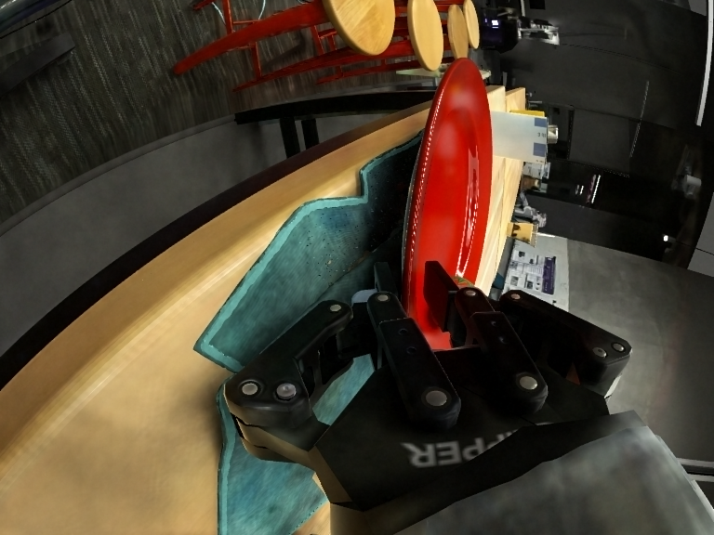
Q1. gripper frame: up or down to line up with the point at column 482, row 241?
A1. down

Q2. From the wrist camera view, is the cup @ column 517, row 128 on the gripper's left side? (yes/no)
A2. no

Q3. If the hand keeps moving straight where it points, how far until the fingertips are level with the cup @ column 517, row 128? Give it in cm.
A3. 25.0 cm

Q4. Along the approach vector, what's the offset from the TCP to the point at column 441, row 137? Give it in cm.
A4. 7.8 cm

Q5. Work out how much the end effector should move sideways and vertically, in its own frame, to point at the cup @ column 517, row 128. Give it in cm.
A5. 20.5 cm right / 10.0 cm up

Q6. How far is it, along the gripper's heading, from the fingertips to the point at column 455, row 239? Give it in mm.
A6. 131 mm

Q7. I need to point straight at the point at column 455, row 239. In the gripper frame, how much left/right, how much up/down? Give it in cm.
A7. 7.7 cm right / 2.2 cm down

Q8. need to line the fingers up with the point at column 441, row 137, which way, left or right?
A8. right

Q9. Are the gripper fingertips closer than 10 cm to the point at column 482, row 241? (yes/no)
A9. no

